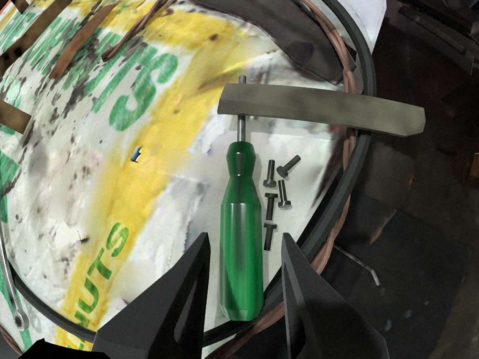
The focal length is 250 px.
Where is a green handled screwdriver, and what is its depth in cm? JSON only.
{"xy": [247, 295], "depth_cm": 12.1}
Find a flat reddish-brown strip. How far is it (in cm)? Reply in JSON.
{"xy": [75, 43], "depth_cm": 15.3}
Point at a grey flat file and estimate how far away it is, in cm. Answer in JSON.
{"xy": [291, 104], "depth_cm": 13.2}
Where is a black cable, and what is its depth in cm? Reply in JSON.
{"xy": [307, 247], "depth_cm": 13.8}
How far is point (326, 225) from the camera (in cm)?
13.8
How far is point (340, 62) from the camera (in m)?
0.151
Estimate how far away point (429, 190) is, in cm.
50.6
